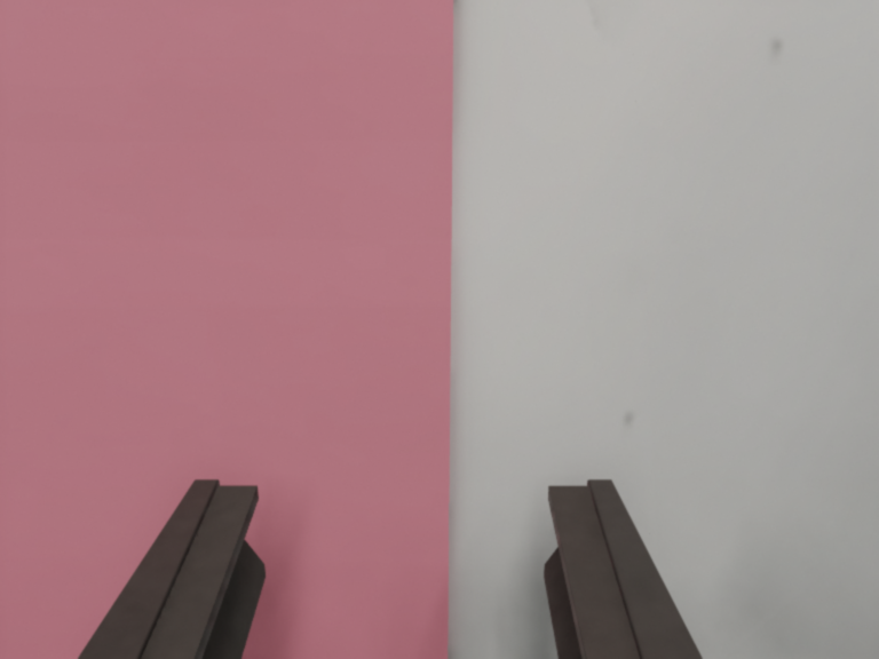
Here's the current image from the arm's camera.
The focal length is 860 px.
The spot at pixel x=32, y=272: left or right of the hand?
Left
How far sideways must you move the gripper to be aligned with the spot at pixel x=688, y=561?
Right 7.0 centimeters
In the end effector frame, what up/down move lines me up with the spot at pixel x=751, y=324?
Up 1.9 centimeters
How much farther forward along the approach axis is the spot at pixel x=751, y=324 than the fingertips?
About 5.9 centimeters
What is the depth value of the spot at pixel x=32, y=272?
About 22.9 centimeters
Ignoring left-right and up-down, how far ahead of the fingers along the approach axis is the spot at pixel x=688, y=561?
About 3.5 centimeters
